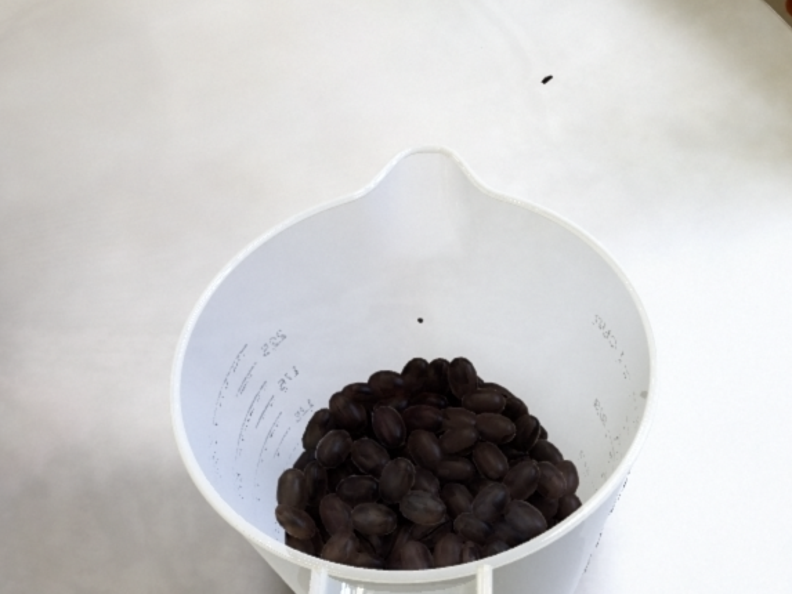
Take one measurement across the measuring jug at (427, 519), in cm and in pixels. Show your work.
Real span ≈ 7.6 cm
Edges: (170, 418), (578, 579)
Apparent span = √((578 − 170)² + (579 − 418)²) = 439 px
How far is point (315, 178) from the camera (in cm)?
29.0
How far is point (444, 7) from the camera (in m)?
0.343
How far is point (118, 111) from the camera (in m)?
0.312
